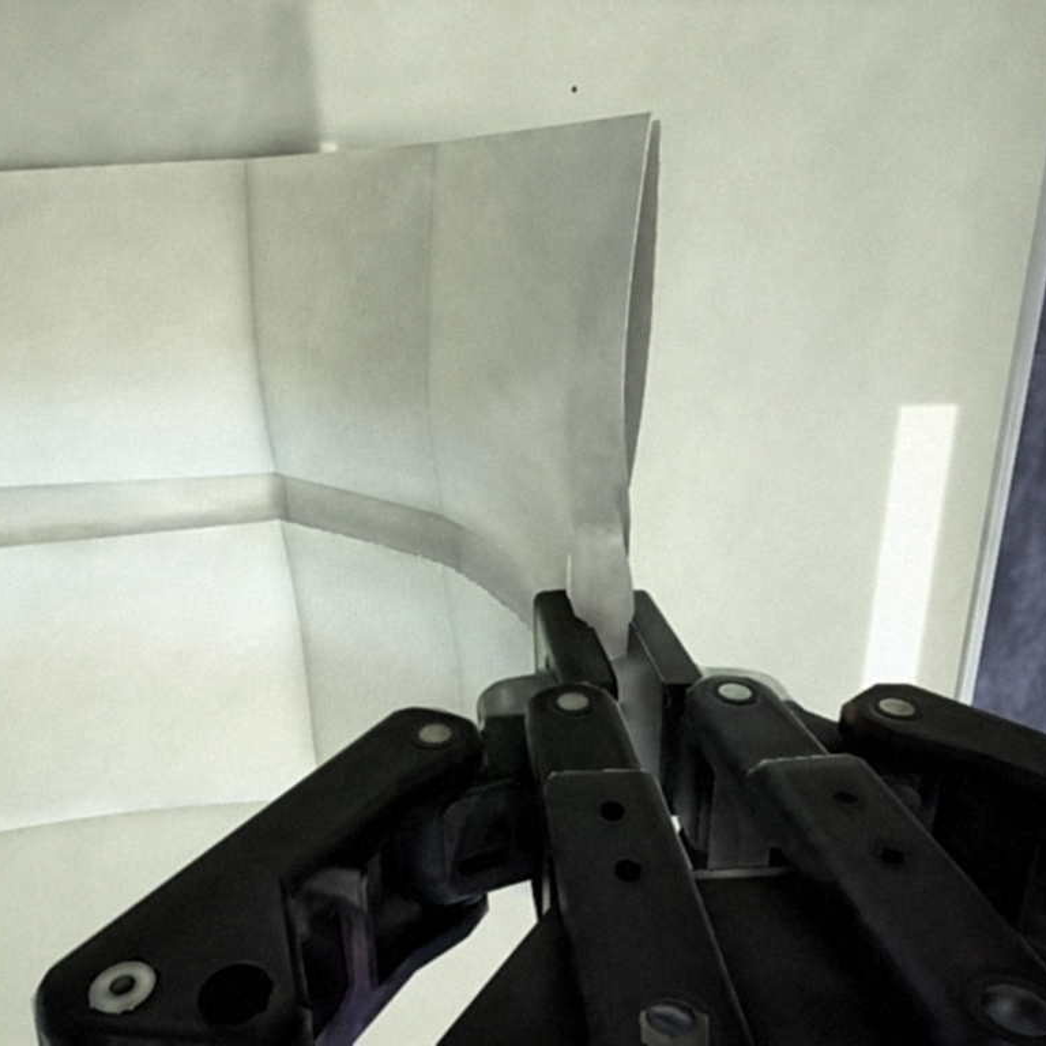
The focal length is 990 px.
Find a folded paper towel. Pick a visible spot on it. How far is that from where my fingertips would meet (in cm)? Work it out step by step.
Where the fingertips would meet: at (589, 638), depth ≈ 17.4 cm
Folded paper towel: at (202, 553), depth ≈ 25.7 cm
Ahead = object depth - fingertip depth = 25.7 - 17.4 = 8.3 cm
Right of the fingertips ≈ -8.8 cm
Down from the fingertips ≈ -1.2 cm
Total distance = √(ahead² + right² + down²) = √(8.3² + (-8.8)² + (-1.2)²) = 12.2 cm
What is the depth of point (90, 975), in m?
0.09
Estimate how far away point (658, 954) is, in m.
0.08
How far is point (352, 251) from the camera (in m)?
0.21
